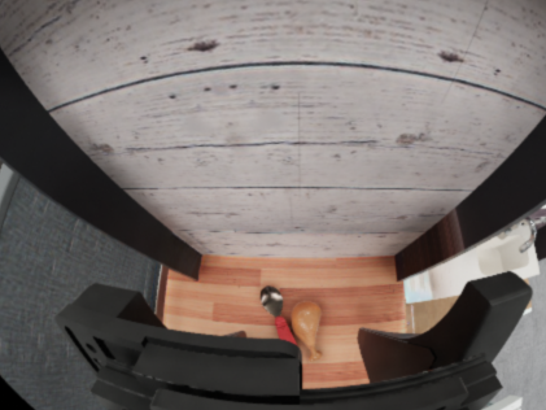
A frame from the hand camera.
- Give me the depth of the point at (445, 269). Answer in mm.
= 347
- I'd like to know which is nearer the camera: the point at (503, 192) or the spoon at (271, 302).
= point at (503, 192)
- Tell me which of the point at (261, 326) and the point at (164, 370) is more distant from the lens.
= point at (261, 326)
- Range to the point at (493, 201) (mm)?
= 141
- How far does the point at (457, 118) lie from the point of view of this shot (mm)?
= 103
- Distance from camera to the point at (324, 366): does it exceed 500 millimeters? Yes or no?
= no
